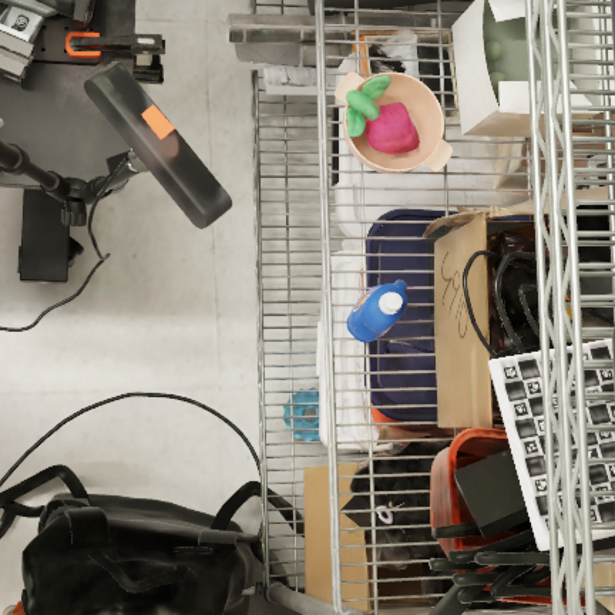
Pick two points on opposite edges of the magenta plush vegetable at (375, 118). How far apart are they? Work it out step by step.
Physical span ≈ 8.8 cm
Edges: (361, 90), (393, 154)
Span in the image = √((393 − 361)² + (154 − 90)²) = 72 px
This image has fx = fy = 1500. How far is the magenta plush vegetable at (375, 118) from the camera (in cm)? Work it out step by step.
Distance = focal length × physical span / span in the image = 1500 × 8.8 / 72 = 183.3 cm
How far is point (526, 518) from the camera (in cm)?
150.2
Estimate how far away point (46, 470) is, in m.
2.32
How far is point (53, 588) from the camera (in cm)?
202.6
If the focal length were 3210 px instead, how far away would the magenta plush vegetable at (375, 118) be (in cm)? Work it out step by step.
Distance = focal length × physical span / span in the image = 3210 × 8.8 / 72 = 392.3 cm
